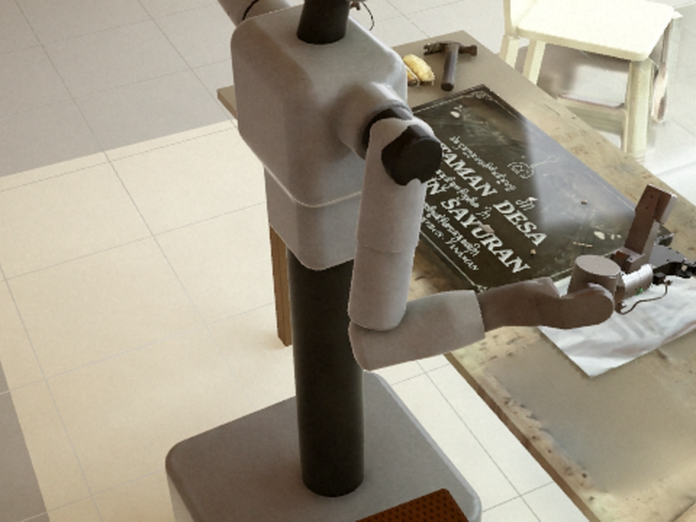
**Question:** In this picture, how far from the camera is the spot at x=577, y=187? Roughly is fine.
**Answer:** Roughly 2.2 m.

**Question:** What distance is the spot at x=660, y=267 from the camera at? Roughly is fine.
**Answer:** Roughly 1.8 m.

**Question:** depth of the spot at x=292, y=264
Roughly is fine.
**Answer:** Roughly 1.9 m.

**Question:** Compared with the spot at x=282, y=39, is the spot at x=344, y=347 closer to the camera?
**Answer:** No.

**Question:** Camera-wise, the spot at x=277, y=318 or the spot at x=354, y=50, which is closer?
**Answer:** The spot at x=354, y=50.

